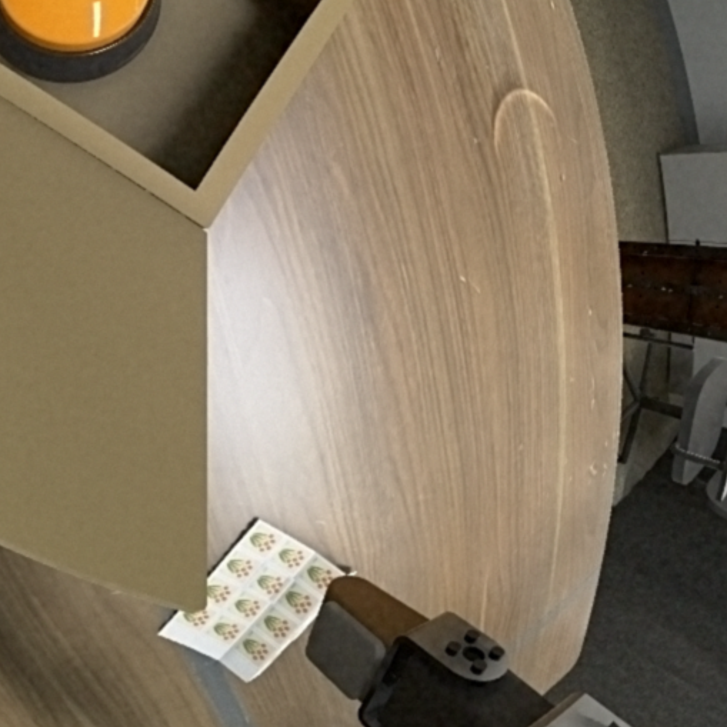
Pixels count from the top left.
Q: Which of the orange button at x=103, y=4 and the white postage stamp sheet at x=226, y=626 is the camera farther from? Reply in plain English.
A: As for the orange button at x=103, y=4 and the white postage stamp sheet at x=226, y=626, the farther away is the white postage stamp sheet.
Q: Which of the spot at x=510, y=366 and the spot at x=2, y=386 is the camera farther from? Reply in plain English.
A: As for the spot at x=510, y=366 and the spot at x=2, y=386, the farther away is the spot at x=510, y=366.
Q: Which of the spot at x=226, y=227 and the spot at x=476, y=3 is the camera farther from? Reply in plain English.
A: As for the spot at x=226, y=227 and the spot at x=476, y=3, the farther away is the spot at x=476, y=3.
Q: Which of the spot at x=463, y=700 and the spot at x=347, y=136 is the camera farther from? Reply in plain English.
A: As for the spot at x=463, y=700 and the spot at x=347, y=136, the farther away is the spot at x=347, y=136.
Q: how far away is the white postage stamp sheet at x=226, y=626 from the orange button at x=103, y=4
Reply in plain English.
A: A string stretched from the orange button at x=103, y=4 to the white postage stamp sheet at x=226, y=626 would measure 352 millimeters.
